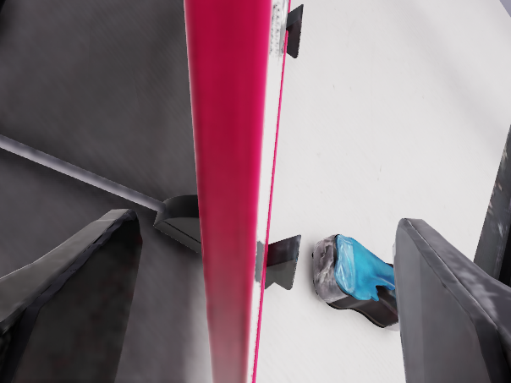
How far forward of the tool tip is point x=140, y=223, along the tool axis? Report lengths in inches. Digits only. 3.0
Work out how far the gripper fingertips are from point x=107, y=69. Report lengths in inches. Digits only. 7.7
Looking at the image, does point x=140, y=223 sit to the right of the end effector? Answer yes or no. No.
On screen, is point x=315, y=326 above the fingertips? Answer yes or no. No.
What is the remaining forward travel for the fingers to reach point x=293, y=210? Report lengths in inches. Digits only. 5.0
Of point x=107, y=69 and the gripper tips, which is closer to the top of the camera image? Point x=107, y=69.
